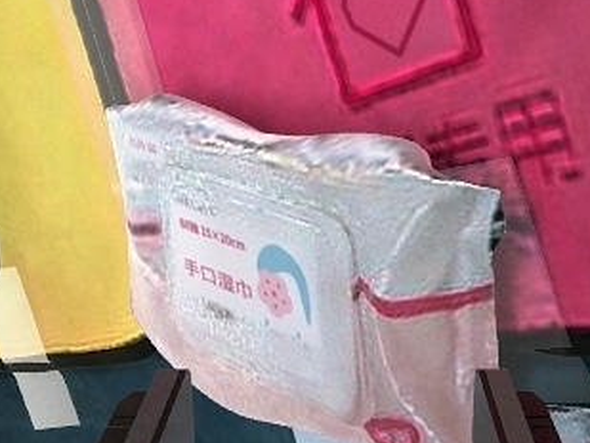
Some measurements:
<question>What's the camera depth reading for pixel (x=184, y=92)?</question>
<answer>Roughly 33.7cm</answer>
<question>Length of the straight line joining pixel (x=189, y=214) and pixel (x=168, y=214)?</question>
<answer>Roughly 1.3cm</answer>
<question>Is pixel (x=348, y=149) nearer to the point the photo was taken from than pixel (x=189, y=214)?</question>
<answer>Yes</answer>
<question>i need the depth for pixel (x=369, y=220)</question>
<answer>Roughly 24.4cm</answer>
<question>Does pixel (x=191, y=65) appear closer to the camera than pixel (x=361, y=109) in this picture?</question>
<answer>No</answer>
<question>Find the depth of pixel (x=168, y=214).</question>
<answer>Roughly 30.6cm</answer>
